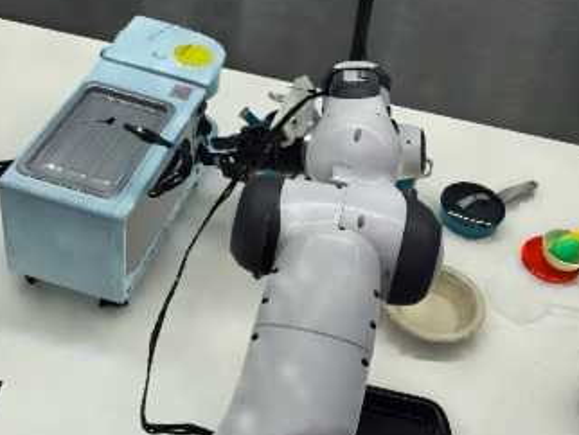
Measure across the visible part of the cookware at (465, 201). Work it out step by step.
Physical span: about 11.2 cm
Endpoints: (444, 190), (503, 220)
Span in the image = sqrt((503 - 444)^2 + (220 - 190)^2) = 66 px
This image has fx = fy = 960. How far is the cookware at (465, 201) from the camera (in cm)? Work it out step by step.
Distance from the camera = focal length * physical span / span in the image = 960 * 11.2 / 66 = 162.9 cm
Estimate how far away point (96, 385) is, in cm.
130.2
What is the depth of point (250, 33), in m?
2.068
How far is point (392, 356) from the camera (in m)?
1.410
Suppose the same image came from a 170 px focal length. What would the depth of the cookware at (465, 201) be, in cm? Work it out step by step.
Distance from the camera = focal length * physical span / span in the image = 170 * 11.2 / 66 = 28.8 cm
